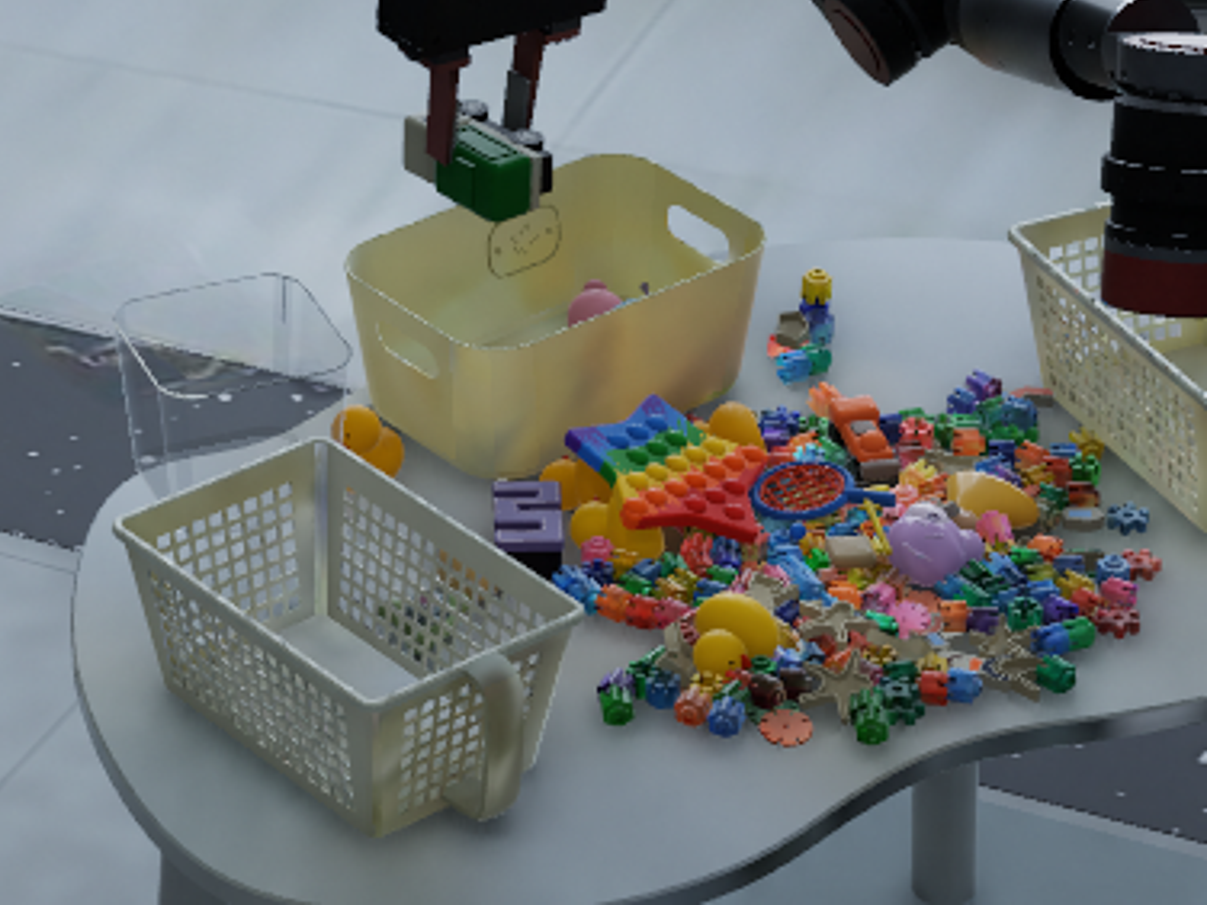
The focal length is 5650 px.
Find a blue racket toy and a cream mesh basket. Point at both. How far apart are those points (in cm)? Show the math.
Blue racket toy: pixel (797, 515), depth ≈ 331.3 cm
Cream mesh basket: pixel (425, 749), depth ≈ 314.4 cm
Gap in the image plane ≈ 25.5 cm
Depth gap = 331.3 − 314.4 = 16.9 cm
Distance = √(gap in the image plane² + depth gap²) = √(25.5² + 16.9²) = 30.6 cm
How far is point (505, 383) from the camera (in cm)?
334.6
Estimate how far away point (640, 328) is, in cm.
339.1
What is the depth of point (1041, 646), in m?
3.217
